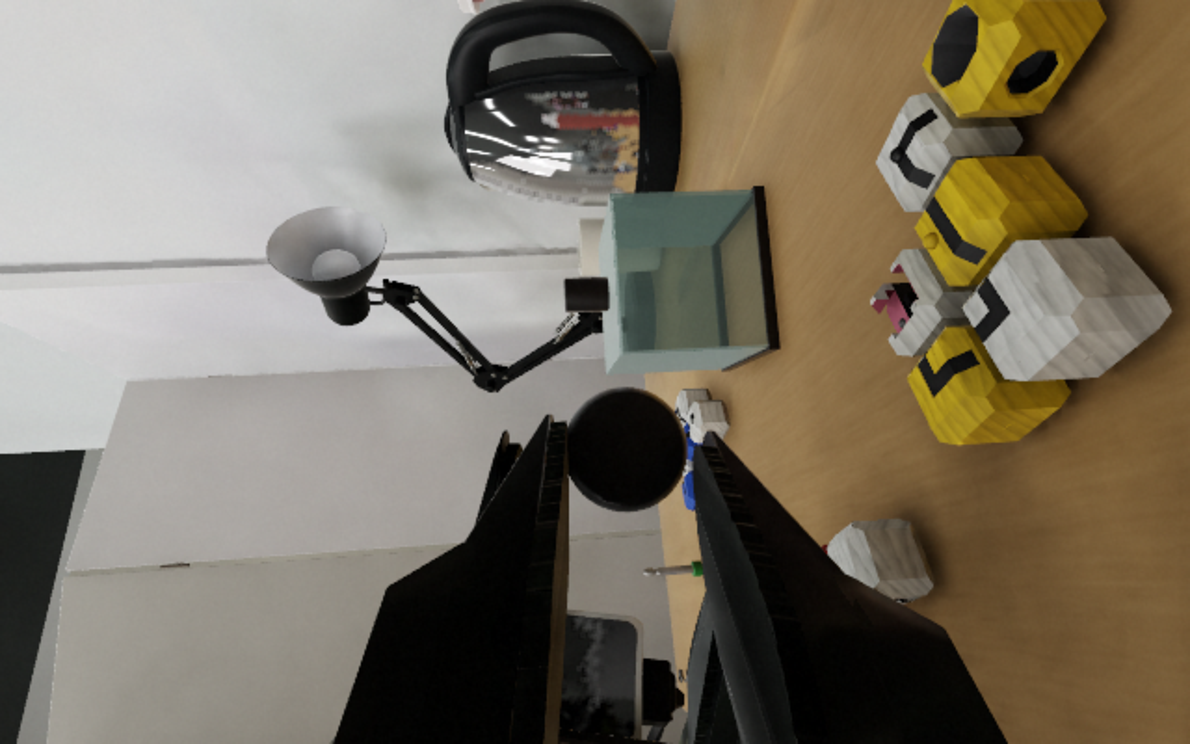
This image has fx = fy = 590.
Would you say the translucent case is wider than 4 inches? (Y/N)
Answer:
Y
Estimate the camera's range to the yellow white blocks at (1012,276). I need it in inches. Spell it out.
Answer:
Five inches
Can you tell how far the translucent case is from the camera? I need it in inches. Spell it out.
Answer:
Fourteen inches
